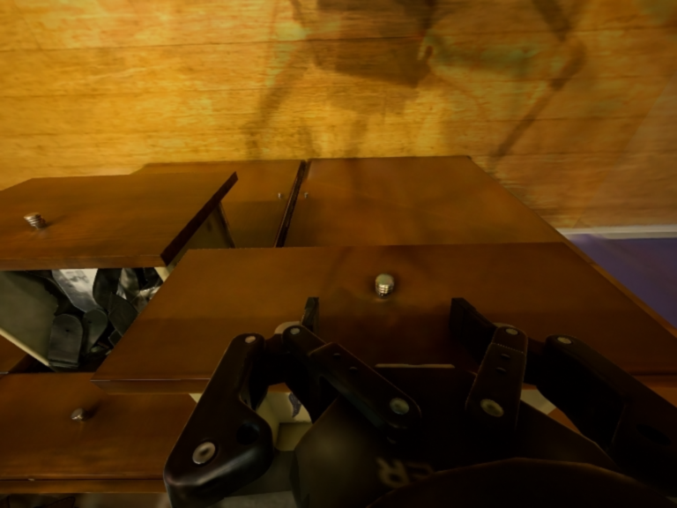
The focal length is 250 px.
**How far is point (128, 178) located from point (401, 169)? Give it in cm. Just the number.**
87.0

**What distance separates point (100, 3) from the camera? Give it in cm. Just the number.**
81.6

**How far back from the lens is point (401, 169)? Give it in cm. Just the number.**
100.7

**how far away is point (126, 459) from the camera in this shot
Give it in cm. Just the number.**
30.2

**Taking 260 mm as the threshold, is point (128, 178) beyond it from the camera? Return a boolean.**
true

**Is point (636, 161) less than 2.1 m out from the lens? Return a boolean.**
true

